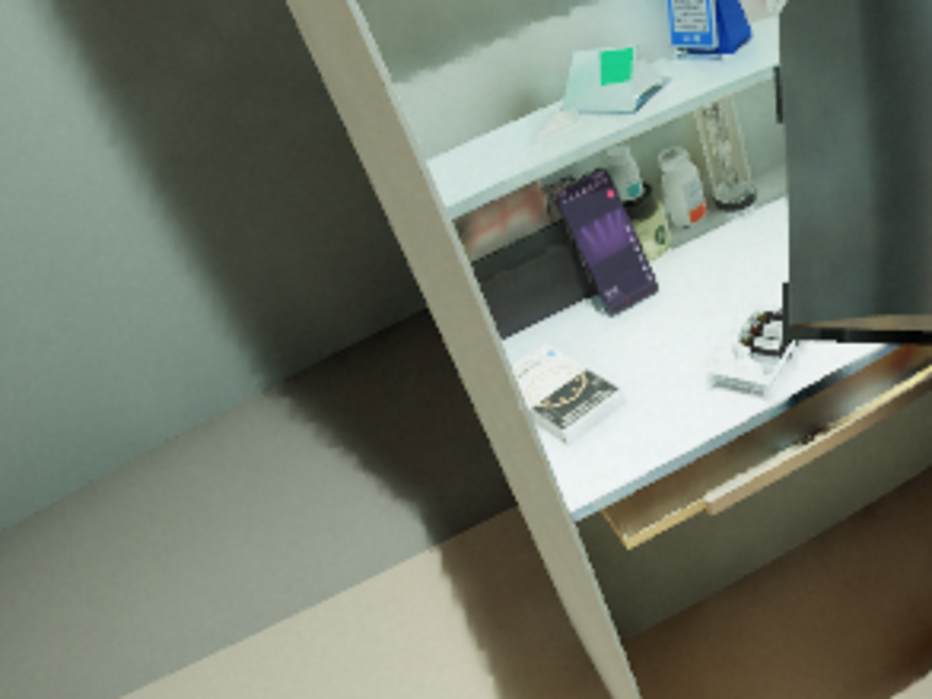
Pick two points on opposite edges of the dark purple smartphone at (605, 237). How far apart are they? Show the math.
Real span ≈ 16.2 cm
Opposite edges: (577, 178), (636, 304)
Span in the image = √((636 - 577)² + (304 - 178)²) = 139 px
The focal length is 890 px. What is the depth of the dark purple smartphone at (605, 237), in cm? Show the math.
Depth = focal length · real span / span in the image = 890 · 16.2 / 139 = 103.7 cm
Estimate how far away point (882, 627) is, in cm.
145.1
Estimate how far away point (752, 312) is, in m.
0.90
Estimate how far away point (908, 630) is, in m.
1.43
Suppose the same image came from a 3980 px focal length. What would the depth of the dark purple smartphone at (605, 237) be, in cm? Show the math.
Depth = focal length · real span / span in the image = 3980 · 16.2 / 139 = 463.9 cm
